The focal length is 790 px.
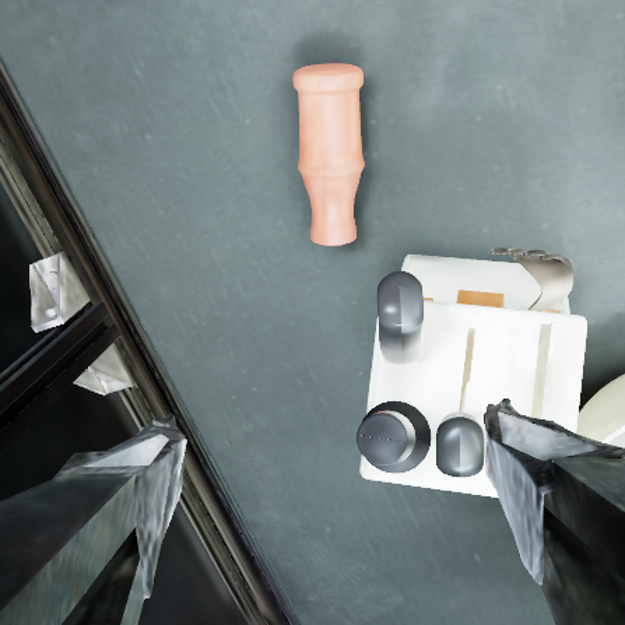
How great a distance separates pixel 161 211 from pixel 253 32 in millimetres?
99

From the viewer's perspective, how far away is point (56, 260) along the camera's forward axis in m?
0.39

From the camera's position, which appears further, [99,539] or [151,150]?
[151,150]

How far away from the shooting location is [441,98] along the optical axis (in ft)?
1.13

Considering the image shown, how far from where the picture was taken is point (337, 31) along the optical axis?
0.34 metres

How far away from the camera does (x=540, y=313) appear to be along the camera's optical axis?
0.877ft

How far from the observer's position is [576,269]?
362 millimetres

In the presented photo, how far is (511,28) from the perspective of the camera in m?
0.33

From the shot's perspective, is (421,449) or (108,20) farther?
(108,20)

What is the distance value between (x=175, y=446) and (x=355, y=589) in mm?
373

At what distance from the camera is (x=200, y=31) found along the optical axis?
0.36 meters

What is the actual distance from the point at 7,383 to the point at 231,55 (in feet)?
0.57

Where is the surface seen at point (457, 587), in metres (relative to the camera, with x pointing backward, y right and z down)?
(-0.454, 0.085, 0.162)

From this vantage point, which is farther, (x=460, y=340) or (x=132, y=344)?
(x=132, y=344)

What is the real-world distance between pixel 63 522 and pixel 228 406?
33.8 cm

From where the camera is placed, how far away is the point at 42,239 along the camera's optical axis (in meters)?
0.40

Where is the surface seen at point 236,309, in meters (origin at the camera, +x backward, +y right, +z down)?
(-0.409, -0.039, -0.001)

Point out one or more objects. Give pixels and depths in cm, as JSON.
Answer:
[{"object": "toy bottle", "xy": [319, 130], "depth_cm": 33.3}, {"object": "toy kitchen knife", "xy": [459, 453], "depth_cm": 21.2}, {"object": "toy sharpening steel", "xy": [393, 443], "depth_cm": 21.7}, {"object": "toy fork", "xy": [546, 269], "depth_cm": 29.0}]
